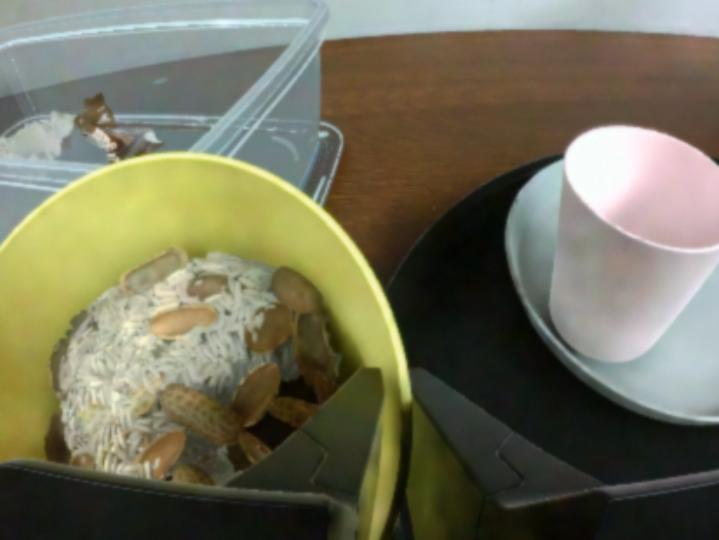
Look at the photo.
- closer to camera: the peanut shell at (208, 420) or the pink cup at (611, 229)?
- The peanut shell
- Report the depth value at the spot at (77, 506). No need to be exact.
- 3 cm
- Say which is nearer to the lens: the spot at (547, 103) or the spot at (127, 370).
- The spot at (127, 370)
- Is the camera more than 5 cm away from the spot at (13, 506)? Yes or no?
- No
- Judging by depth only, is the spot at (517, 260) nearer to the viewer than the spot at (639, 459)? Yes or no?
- No
